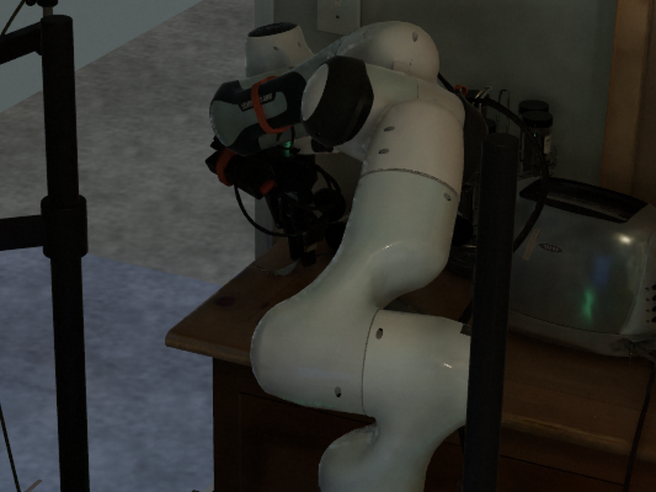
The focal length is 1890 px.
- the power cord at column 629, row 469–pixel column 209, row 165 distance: 0.74 metres
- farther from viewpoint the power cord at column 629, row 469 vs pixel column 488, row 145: the power cord at column 629, row 469
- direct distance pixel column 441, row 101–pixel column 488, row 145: 0.64 metres
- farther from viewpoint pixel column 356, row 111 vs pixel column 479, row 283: pixel column 356, row 111
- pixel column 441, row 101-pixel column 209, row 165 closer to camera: pixel column 441, row 101
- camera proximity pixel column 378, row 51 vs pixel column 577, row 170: pixel column 378, row 51
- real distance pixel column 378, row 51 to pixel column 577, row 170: 0.64 metres
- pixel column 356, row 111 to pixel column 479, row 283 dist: 0.56 metres
